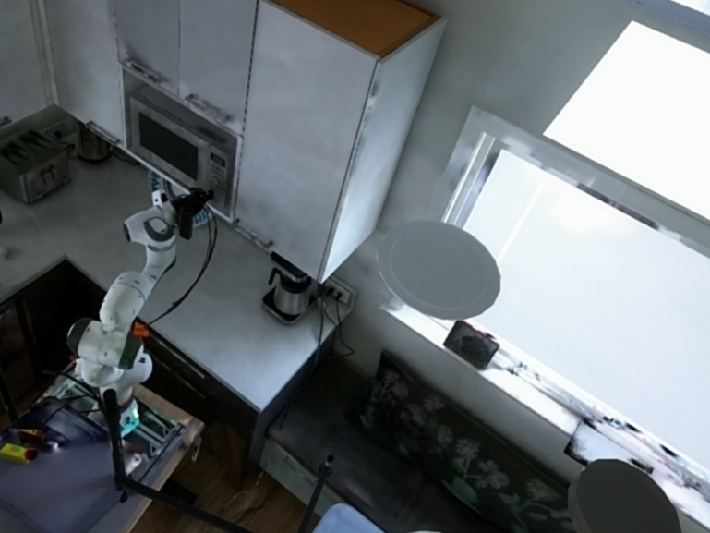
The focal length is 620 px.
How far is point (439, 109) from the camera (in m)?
1.993
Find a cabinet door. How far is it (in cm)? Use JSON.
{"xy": [295, 175], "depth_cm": 199.3}
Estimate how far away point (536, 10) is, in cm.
165.5
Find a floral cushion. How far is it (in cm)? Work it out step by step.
Location: (485, 470)
Opposite edges: (447, 490), (490, 431)
Span in pixels = sqrt((490 - 447)**2 + (490 - 431)**2) = 73 px
Real span ~ 30.9 cm
Depth = focal length * real span / span in pixels = 620 * 30.9 / 73 = 262.4 cm
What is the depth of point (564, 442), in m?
2.433
